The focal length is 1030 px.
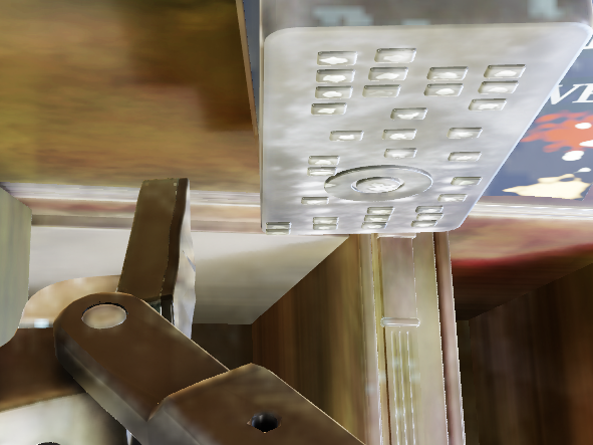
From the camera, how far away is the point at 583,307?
58.8 cm

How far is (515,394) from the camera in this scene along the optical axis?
0.67 m

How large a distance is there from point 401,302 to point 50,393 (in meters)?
0.37

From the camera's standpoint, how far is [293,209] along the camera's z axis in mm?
277

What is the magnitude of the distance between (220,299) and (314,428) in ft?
1.74

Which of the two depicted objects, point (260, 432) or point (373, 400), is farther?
point (373, 400)

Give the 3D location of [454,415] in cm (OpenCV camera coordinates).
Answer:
(7.0, 8.6, 46.6)

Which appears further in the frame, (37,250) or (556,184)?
(37,250)

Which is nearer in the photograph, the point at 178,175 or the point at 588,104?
the point at 588,104

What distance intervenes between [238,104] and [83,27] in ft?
0.24

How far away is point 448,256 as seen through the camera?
487 mm

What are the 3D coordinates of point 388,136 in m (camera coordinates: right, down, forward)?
(0.020, -0.019, 0.223)

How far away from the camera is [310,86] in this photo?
19.8cm

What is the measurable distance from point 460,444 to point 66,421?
0.37 m

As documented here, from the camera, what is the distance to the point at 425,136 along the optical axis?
0.23 m

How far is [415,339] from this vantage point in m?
0.47

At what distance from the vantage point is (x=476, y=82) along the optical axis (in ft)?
0.65

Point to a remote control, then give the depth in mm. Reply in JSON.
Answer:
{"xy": [351, 22], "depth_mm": 174}
